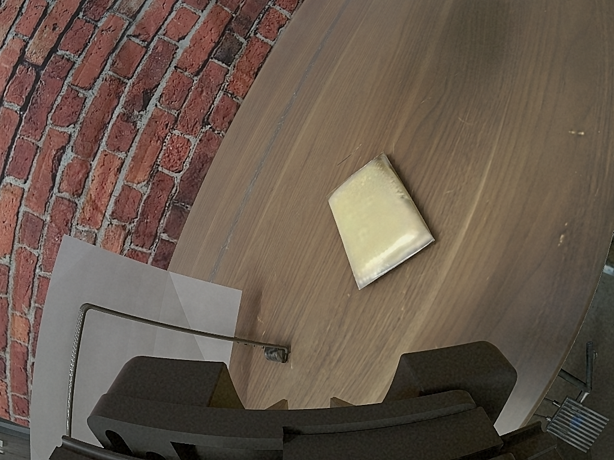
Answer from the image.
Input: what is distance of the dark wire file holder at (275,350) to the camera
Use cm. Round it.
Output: 30
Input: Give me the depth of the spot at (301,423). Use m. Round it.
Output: 0.03
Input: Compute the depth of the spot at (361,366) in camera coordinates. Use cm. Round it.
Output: 24
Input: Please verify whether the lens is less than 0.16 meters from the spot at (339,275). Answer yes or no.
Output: No.
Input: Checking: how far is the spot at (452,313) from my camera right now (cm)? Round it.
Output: 20
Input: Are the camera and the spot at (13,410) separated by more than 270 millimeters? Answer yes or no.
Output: Yes.
